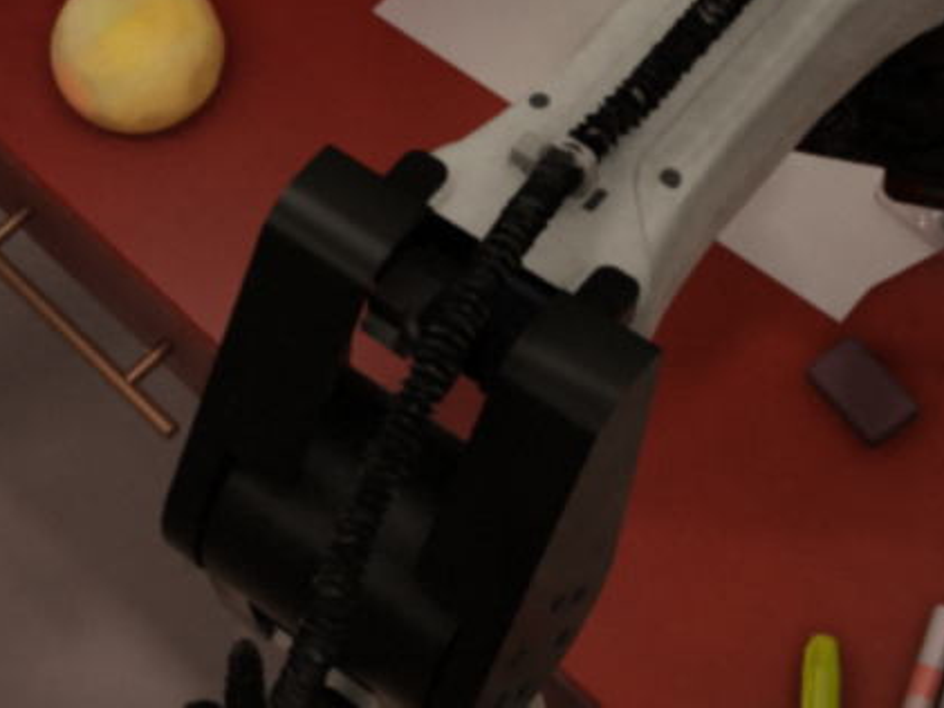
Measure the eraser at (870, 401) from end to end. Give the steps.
True size ≈ 4.0 cm
Edge pixels: (826, 352), (899, 432)
Apparent size = √((899 − 826)² + (432 − 352)²) = 108 px
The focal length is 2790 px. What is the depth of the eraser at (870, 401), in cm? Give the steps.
Distance = focal length × true size / apparent size = 2790 × 4.0 / 108 = 103.3 cm
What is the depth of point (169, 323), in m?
1.201
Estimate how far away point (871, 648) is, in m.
1.021
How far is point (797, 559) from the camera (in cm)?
104.1
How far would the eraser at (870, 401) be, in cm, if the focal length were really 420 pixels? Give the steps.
Distance = focal length × true size / apparent size = 420 × 4.0 / 108 = 15.6 cm
